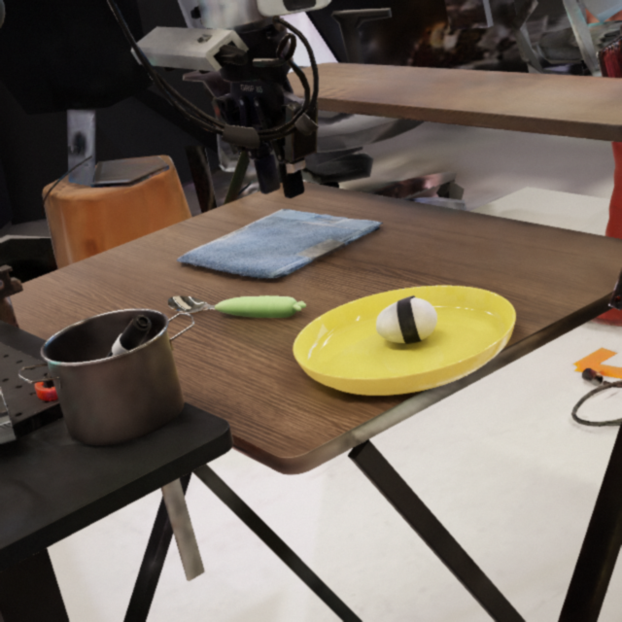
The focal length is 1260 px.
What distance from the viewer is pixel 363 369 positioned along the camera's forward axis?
3.316 feet

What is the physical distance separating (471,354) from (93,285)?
0.53 metres

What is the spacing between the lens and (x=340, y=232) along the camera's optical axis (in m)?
1.35

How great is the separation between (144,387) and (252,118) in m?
0.44

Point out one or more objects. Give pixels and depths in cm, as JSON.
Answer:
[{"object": "blue towel", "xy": [259, 240], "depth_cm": 137.7}, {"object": "metal pot", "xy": [143, 373], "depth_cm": 90.1}, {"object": "green handled spoon", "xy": [270, 307], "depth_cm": 116.5}]

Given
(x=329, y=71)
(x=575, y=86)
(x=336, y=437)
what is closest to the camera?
(x=336, y=437)

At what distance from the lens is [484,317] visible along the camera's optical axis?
3.494 ft

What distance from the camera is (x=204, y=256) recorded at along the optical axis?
4.469ft

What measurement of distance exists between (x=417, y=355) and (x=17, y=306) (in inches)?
20.86

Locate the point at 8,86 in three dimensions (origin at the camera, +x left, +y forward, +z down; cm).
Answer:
(67.0, 278.8, -49.6)

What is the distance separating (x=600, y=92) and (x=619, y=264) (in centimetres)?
17.7

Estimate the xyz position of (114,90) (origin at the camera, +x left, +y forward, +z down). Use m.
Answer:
(0.443, 2.832, -0.495)

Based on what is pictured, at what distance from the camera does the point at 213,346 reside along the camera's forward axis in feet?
3.73

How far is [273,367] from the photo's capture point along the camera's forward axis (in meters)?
1.06

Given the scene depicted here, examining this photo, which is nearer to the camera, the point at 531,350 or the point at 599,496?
the point at 531,350

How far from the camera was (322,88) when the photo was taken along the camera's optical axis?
145.1 cm

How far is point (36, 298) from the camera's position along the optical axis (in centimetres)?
136.9

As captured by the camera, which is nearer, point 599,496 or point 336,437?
point 336,437
